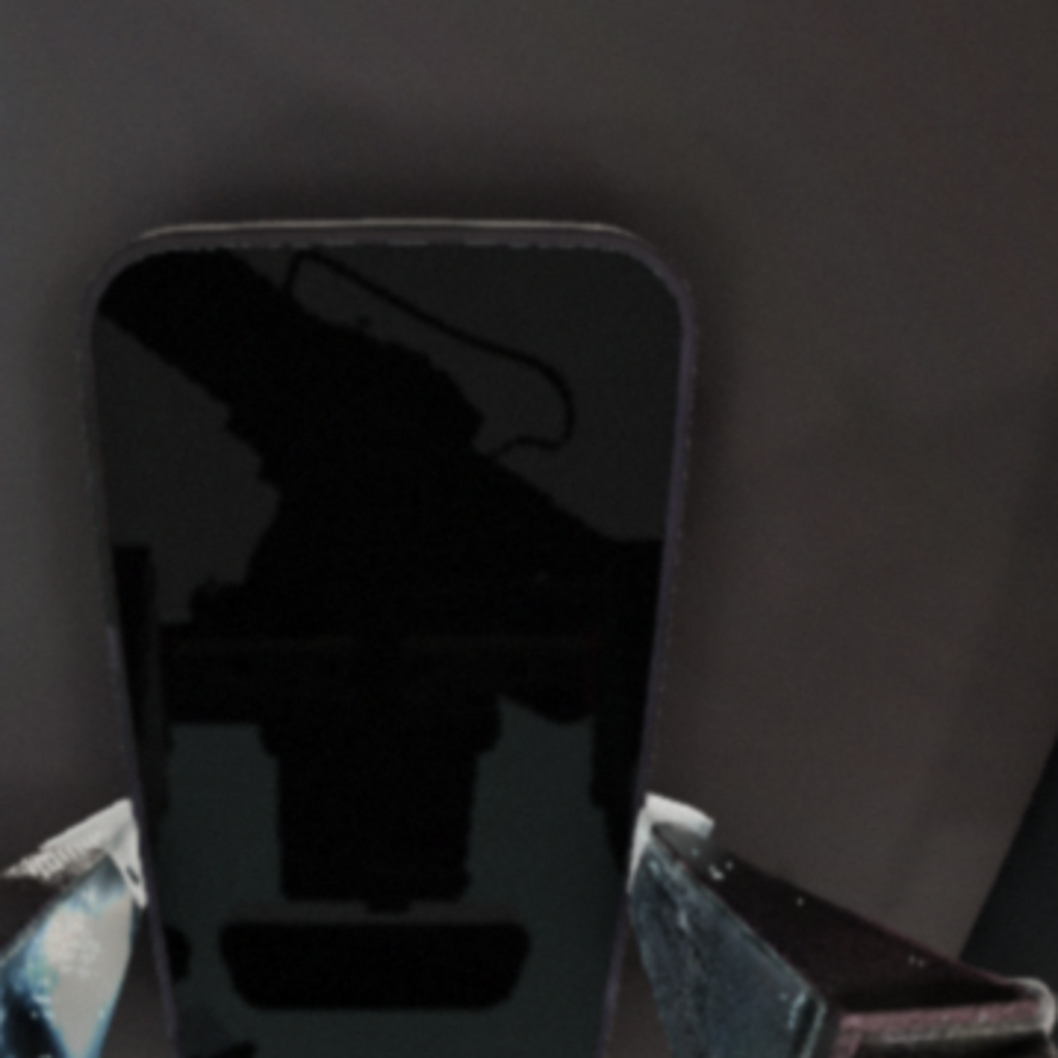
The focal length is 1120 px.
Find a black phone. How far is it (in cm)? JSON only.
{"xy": [411, 443], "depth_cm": 14.4}
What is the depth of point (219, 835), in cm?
17.2
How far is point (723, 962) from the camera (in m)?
0.135
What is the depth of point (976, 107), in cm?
13.6
